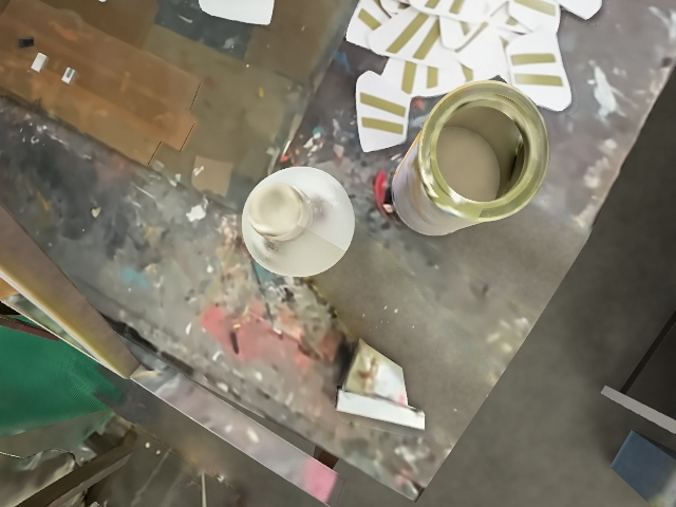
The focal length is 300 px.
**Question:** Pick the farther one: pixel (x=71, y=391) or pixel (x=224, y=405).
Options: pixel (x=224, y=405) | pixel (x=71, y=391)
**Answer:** pixel (x=71, y=391)

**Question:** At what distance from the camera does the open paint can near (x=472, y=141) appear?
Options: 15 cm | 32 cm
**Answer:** 32 cm

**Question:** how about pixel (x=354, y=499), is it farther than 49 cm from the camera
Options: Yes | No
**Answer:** Yes

